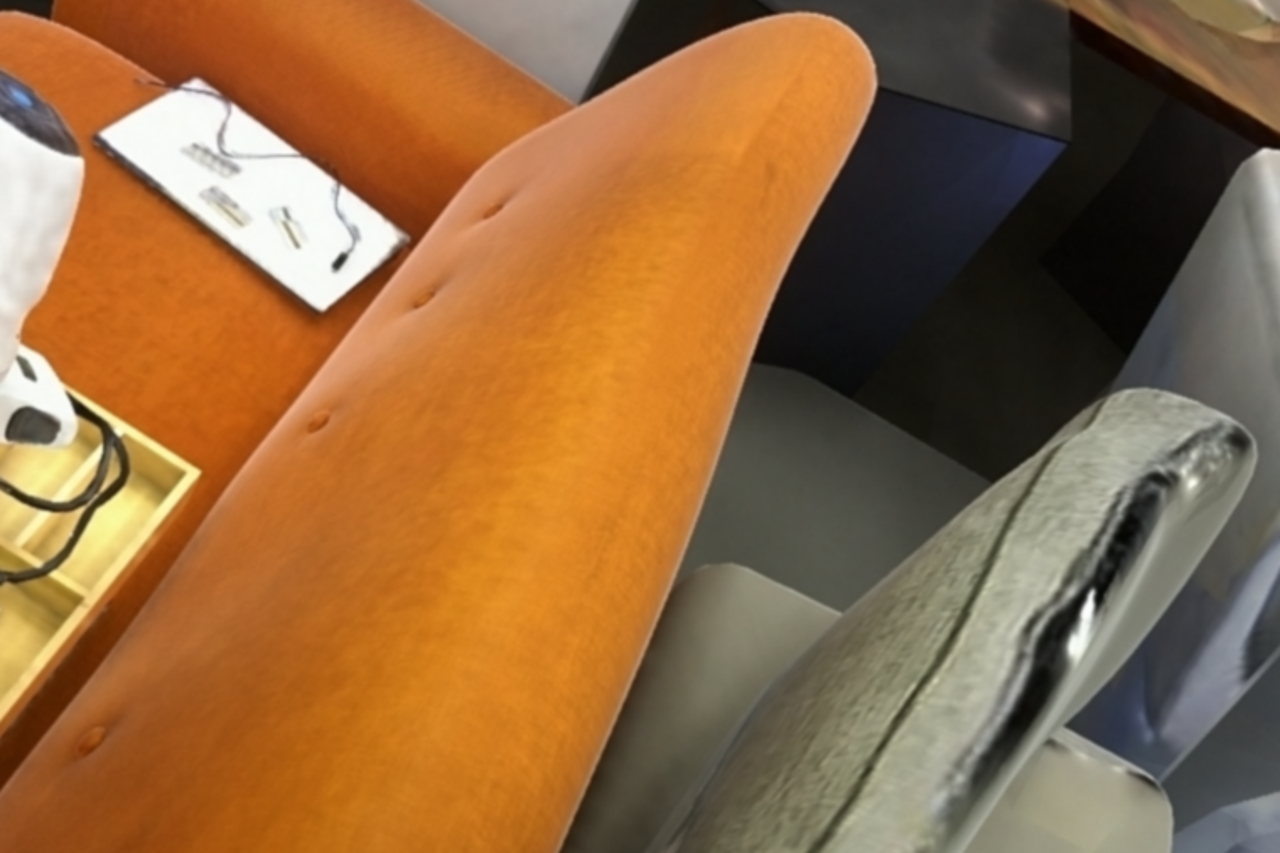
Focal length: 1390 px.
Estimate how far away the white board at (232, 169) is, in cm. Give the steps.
Physical size: about 30.9 cm
Endpoints: (148, 103), (370, 277)
Size in pixels = sqrt((370 - 148)^2 + (277 - 103)^2) = 282 px
Depth = focal length * physical size / size in pixels = 1390 * 30.9 / 282 = 152.3 cm
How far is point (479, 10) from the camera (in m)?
1.616
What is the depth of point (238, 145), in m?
1.523
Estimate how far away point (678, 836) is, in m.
0.800
